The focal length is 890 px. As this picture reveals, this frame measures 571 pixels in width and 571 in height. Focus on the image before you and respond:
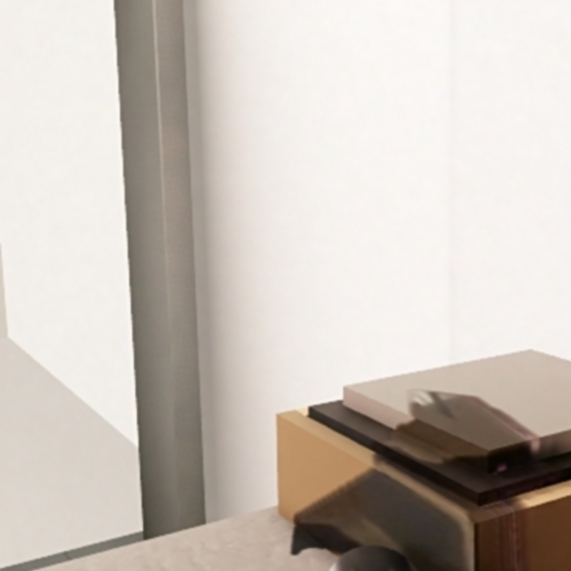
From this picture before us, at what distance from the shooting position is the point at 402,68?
1.13 m

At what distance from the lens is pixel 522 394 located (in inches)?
27.87

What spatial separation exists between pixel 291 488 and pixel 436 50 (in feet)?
1.93

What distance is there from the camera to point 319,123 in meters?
1.32

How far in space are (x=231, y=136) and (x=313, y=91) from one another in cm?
30.0

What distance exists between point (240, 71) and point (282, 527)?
0.98 metres

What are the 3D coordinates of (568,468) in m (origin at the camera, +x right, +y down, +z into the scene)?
(0.186, 0.121, 0.609)

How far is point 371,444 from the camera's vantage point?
662 millimetres

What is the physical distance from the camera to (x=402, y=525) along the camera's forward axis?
23.91 inches

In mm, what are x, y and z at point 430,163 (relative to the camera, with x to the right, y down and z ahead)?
(178, -151, 1107)

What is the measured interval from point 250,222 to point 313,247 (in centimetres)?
21.9

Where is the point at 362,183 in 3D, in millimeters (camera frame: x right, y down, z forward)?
(106, -142, 1243)

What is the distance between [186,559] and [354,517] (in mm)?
133

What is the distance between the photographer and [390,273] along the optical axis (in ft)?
3.97

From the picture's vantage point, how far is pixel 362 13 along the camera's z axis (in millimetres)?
1193

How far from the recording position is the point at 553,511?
1.902ft

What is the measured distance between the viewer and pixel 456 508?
1.855ft

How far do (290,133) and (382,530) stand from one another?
0.88 m
